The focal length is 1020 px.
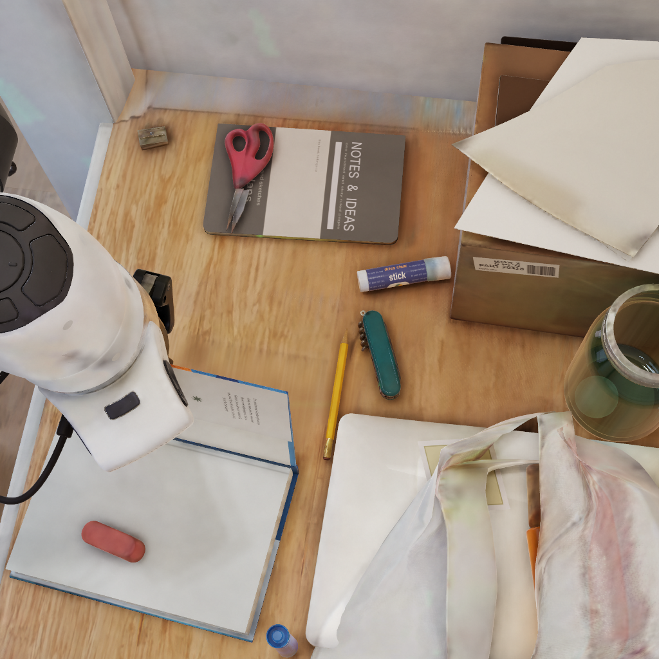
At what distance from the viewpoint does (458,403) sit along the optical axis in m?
0.985

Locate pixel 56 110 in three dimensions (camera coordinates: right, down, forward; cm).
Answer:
(-30.4, -24.4, 113.4)

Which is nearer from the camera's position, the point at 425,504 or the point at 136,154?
the point at 425,504

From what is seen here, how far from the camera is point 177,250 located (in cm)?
106.0

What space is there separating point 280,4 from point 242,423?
42.7 cm

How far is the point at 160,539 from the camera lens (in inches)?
36.13

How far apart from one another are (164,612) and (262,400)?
24.3 cm

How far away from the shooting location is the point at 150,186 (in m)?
1.090

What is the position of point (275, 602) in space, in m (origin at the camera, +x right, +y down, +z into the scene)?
(-0.049, 0.248, 0.922)

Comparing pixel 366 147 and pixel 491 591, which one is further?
pixel 366 147

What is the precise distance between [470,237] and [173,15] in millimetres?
418

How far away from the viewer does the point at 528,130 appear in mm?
874

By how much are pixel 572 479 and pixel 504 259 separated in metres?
0.204

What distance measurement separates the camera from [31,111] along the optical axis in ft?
3.770

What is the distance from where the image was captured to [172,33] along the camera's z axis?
1078 mm

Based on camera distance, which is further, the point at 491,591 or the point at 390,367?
the point at 390,367

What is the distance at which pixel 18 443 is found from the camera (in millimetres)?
1756
